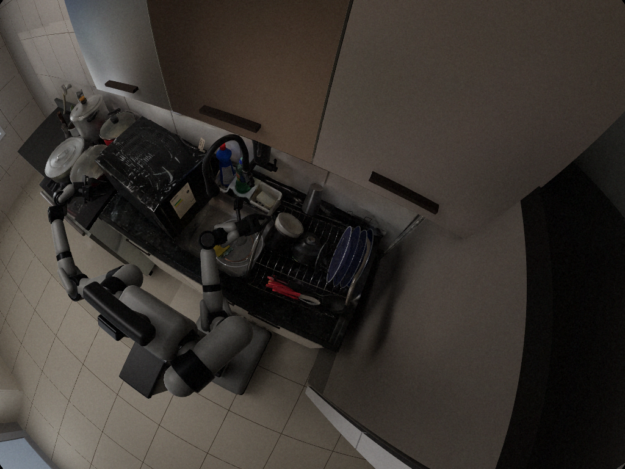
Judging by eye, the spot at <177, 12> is 31.6 centimeters from the camera.
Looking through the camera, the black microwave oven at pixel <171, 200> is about 88.3 centimeters away.
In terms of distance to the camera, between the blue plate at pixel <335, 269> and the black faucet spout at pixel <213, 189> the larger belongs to the blue plate.
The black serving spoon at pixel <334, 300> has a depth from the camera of 101.8 centimeters.
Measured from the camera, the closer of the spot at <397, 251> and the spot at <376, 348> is the spot at <376, 348>.
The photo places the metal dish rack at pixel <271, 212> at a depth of 100.5 centimeters.
